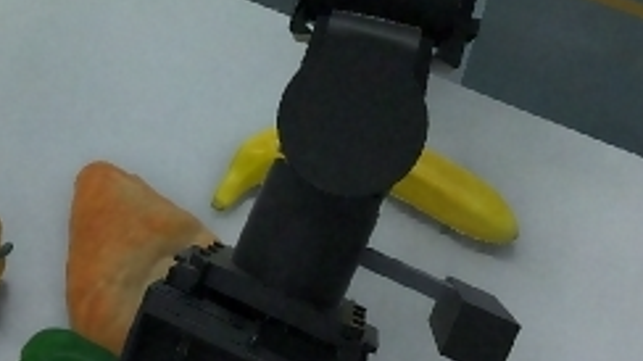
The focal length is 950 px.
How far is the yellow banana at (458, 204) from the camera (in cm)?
60.5
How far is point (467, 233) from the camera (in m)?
0.611
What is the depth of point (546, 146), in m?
0.690
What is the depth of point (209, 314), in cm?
40.5
